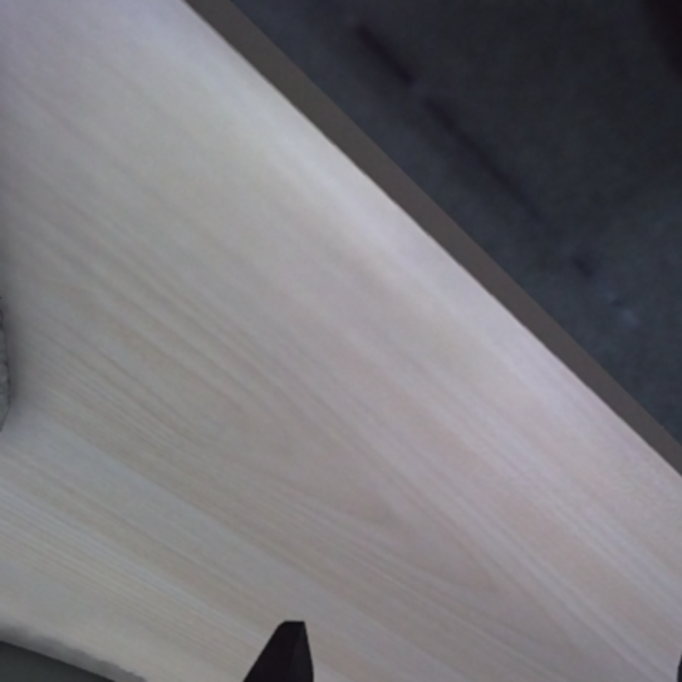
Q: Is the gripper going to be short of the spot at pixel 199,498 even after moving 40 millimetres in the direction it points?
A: yes
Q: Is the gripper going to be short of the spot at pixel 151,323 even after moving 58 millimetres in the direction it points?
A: yes
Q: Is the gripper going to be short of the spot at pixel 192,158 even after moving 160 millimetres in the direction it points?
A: no
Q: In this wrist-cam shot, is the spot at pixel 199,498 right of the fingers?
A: no
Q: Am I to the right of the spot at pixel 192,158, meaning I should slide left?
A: yes
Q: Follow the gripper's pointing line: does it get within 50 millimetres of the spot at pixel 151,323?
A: no
